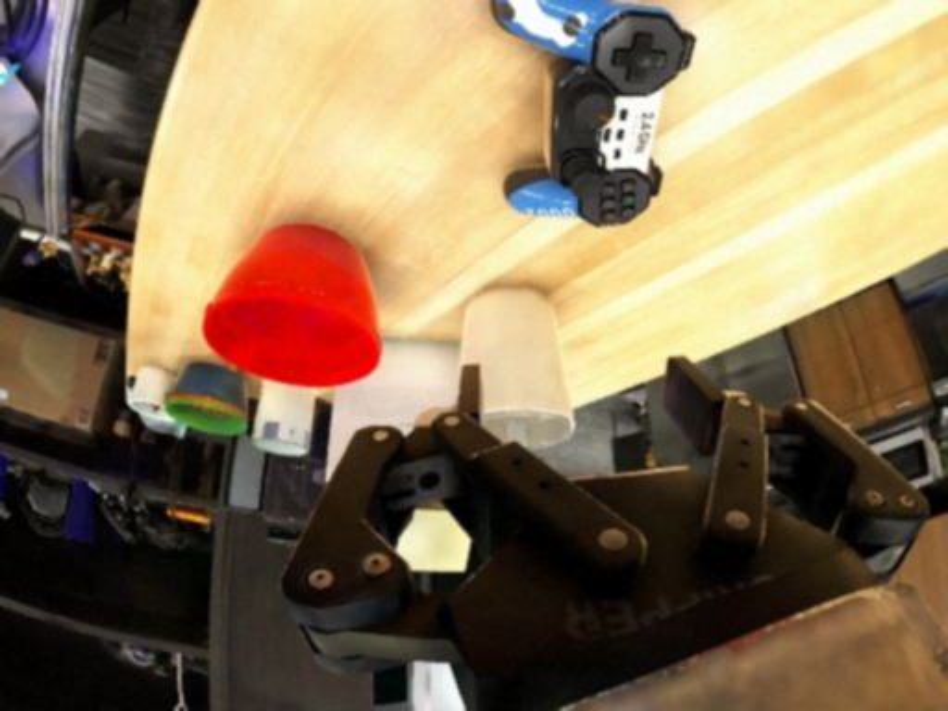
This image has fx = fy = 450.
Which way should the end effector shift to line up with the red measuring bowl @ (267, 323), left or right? left
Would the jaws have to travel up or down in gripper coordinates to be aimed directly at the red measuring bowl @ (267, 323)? down
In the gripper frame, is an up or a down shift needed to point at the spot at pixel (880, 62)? up
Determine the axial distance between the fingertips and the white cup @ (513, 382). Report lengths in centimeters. 14.2
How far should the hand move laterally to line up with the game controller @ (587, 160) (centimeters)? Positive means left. -2.0
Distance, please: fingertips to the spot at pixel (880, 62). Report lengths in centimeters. 28.6
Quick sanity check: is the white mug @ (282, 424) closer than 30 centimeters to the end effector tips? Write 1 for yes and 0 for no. 0
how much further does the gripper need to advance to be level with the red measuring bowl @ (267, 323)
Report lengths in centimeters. 19.7
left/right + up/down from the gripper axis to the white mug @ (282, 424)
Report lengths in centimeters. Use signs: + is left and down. 26.3, 18.9
